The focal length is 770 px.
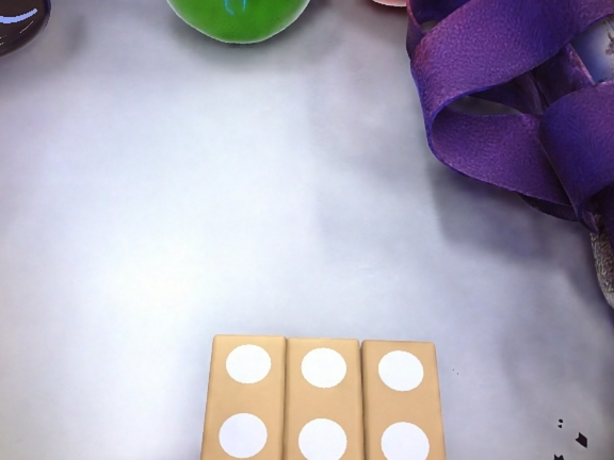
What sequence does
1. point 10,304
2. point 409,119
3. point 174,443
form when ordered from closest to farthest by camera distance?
point 174,443
point 10,304
point 409,119

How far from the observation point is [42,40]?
1.193ft

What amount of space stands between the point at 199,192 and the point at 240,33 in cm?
8.4

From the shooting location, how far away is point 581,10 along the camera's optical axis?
0.27 meters

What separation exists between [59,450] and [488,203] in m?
0.18

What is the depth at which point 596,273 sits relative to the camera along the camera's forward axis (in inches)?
11.25

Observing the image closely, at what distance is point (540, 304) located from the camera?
27.7cm

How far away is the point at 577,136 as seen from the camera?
0.816 ft

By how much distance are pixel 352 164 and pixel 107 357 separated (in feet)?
0.41

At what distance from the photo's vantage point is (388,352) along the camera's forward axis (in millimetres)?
196

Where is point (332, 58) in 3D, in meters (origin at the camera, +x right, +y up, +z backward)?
(0.012, 0.080, -0.361)

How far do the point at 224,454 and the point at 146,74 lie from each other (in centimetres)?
21.8

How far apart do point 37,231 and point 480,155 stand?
0.546 feet

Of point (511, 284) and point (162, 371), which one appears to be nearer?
point (162, 371)

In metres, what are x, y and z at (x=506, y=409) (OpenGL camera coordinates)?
(0.065, -0.058, -0.250)

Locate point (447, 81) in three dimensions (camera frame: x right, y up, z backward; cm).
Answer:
(4.9, 5.2, -26.9)

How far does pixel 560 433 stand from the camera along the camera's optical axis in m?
0.25

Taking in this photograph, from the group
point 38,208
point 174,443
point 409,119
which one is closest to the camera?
point 174,443

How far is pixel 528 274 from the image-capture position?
0.934 feet

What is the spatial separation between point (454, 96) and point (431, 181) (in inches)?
2.23

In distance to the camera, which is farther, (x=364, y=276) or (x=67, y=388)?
(x=364, y=276)

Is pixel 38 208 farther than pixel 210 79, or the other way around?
pixel 210 79

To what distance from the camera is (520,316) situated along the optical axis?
10.74 inches
